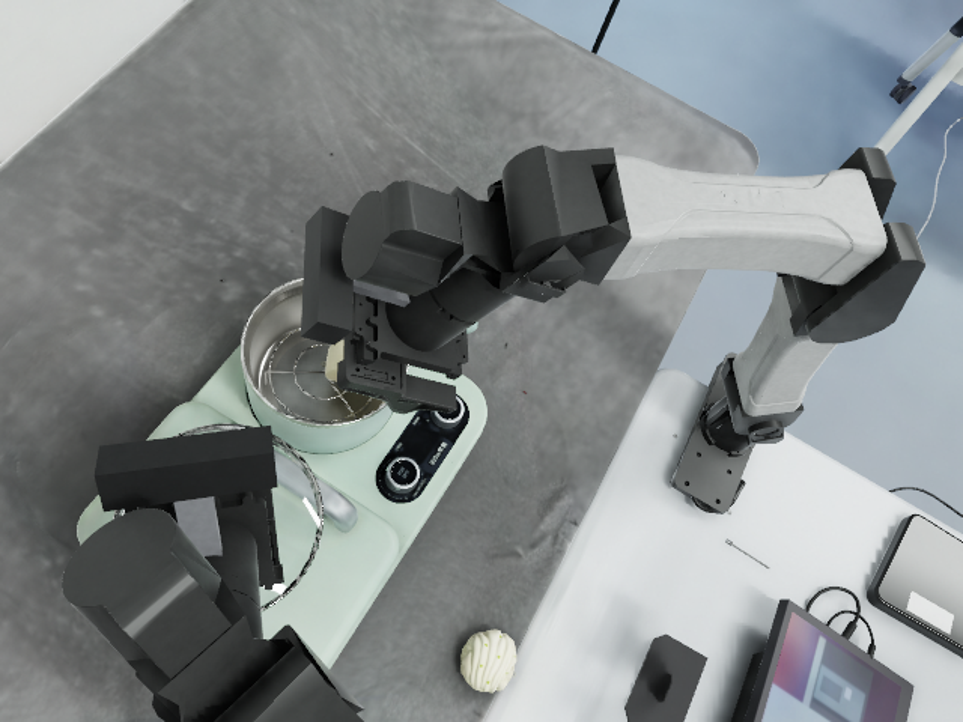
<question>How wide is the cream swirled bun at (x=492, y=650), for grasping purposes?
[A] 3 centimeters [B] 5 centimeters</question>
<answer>B</answer>
